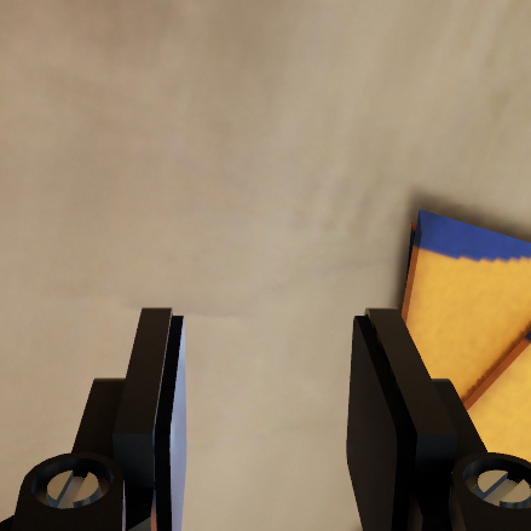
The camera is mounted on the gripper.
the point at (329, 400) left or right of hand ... right
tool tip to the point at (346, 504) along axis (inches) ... 3.3
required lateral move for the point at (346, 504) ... right
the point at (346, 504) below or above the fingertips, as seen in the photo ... below
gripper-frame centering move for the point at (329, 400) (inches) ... right 0.9 and down 2.2
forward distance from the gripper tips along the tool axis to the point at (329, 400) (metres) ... 0.083
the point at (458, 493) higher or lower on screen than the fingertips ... lower
